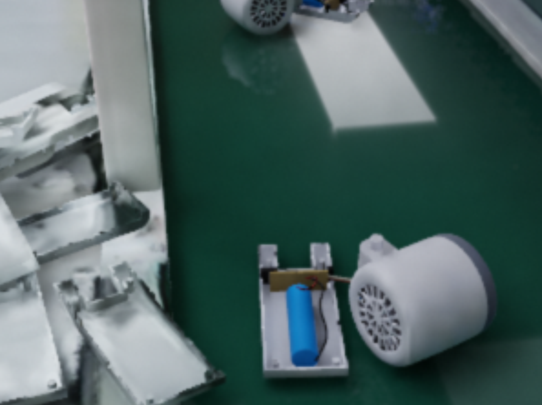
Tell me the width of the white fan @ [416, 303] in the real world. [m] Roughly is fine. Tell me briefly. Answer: It's about 0.07 metres across.
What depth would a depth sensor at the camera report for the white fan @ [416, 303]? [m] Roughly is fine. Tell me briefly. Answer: That's 0.40 metres.
